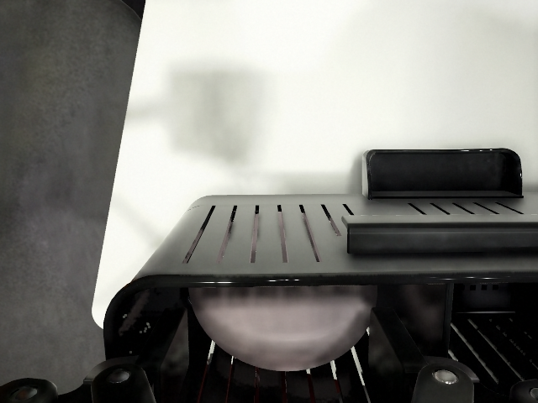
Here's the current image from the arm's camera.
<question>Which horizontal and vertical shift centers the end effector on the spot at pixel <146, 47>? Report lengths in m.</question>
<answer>Move 0.062 m left and 0.103 m up to align with the spot at pixel <146, 47>.</answer>
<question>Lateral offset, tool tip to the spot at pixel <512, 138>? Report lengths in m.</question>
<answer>0.120 m right, roughly.</answer>
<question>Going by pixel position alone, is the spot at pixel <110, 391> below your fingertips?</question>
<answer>Yes.</answer>
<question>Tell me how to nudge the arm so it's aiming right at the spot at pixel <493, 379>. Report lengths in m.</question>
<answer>Shift it 0.082 m right and 0.027 m down.</answer>
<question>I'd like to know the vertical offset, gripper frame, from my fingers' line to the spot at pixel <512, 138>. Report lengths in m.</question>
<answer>Jog 0.059 m up.</answer>
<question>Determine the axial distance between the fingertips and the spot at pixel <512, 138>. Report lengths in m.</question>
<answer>It's 0.085 m.</answer>
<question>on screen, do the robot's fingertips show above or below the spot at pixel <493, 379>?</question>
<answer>In the shot, the robot's fingertips are above the spot at pixel <493, 379>.</answer>
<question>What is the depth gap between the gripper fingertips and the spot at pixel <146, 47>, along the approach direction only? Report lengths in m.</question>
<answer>Something like 0.084 m.</answer>
